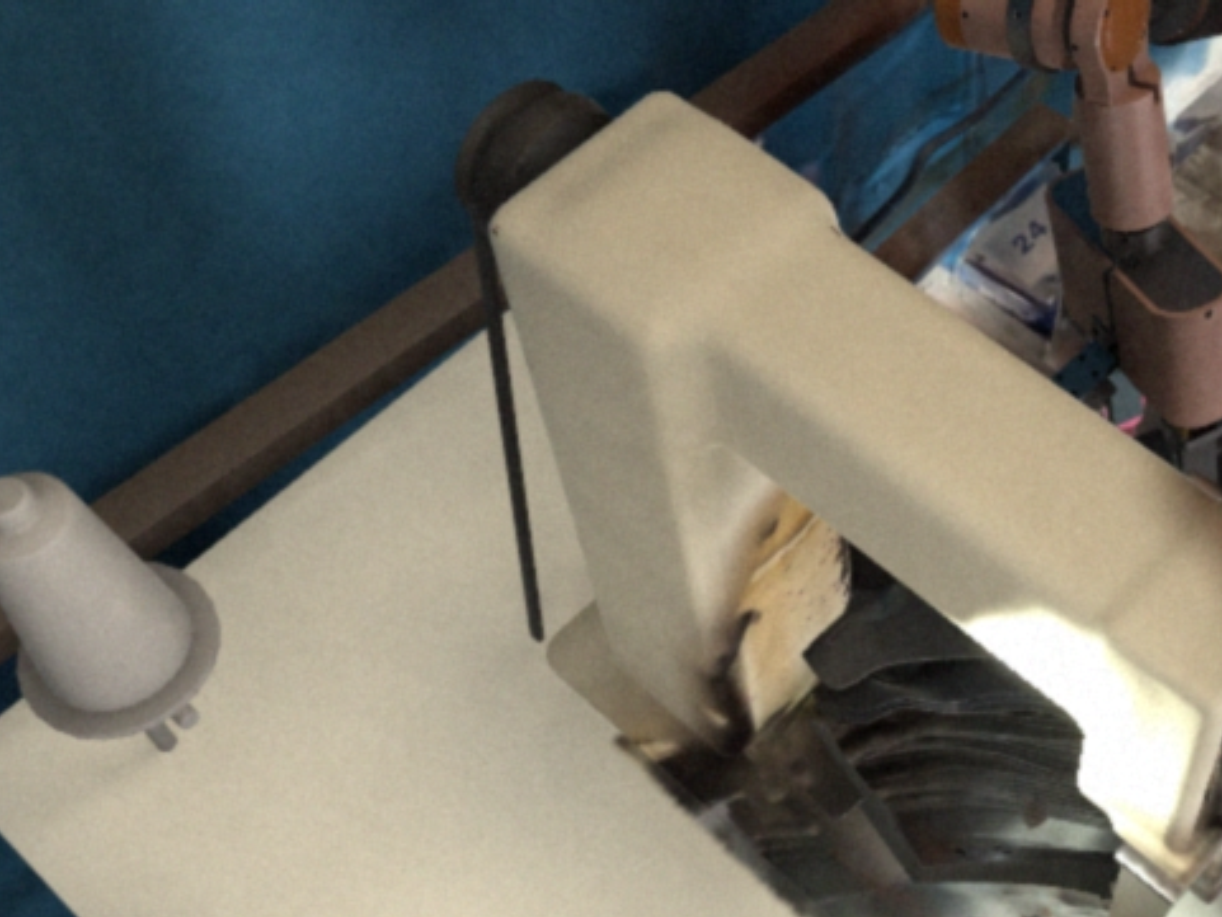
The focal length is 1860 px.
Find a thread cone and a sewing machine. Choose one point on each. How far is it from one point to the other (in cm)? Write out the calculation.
Thread cone: pixel (19, 532), depth ≈ 74.1 cm
Sewing machine: pixel (659, 341), depth ≈ 75.7 cm
Offset in the image plane ≈ 26.4 cm
Depth offset = 75.7 - 74.1 = 1.6 cm
Total distance = √(offset in the image plane² + depth offset²) = √(26.4² + 1.6²) = 26.4 cm
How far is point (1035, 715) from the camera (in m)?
1.062
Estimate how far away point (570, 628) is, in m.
1.141
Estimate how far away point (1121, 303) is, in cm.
99.4
